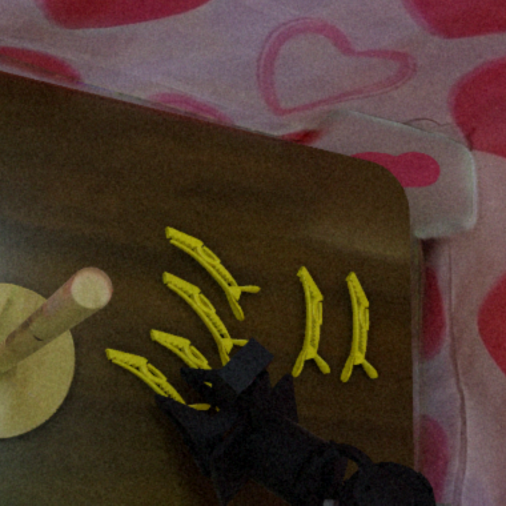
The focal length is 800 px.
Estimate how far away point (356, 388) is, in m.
0.81
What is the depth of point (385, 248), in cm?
86.8
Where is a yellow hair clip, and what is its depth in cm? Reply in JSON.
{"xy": [172, 342], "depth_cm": 74.8}
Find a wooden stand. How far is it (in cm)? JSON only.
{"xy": [17, 380], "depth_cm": 69.4}
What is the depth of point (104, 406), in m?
0.72
